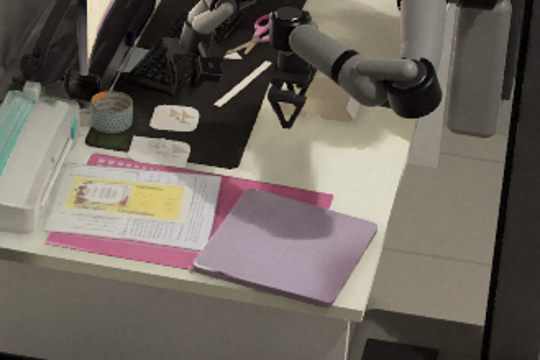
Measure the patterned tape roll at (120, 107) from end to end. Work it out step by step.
Real span ≈ 7.7 cm
Edge pixels: (90, 111), (132, 111)
Apparent span = 132 − 90 = 42 px
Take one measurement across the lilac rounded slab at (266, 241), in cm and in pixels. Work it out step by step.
Real span ≈ 25.5 cm
Edge pixels: (216, 228), (356, 266)
Apparent span = √((356 − 216)² + (266 − 228)²) = 145 px
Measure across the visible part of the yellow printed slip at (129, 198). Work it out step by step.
Real span ≈ 21.8 cm
Edge pixels: (65, 193), (190, 204)
Apparent span = √((190 − 65)² + (204 − 193)²) = 125 px
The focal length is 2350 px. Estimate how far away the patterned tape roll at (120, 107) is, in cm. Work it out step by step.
Distance = focal length × real span ÷ apparent span = 2350 × 7.7 ÷ 42 = 430.8 cm
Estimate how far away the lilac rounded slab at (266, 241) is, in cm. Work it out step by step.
Distance = focal length × real span ÷ apparent span = 2350 × 25.5 ÷ 145 = 413.3 cm
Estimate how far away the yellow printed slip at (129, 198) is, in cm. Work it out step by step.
Distance = focal length × real span ÷ apparent span = 2350 × 21.8 ÷ 125 = 409.8 cm
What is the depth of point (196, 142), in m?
4.301
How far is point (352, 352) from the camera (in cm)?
473.8
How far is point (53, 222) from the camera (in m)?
4.031
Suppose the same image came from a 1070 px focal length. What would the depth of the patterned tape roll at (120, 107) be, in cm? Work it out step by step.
Distance = focal length × real span ÷ apparent span = 1070 × 7.7 ÷ 42 = 196.2 cm
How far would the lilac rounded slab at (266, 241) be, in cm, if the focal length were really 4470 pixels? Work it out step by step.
Distance = focal length × real span ÷ apparent span = 4470 × 25.5 ÷ 145 = 786.1 cm
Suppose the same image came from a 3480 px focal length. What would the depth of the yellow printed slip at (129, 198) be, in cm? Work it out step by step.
Distance = focal length × real span ÷ apparent span = 3480 × 21.8 ÷ 125 = 606.9 cm
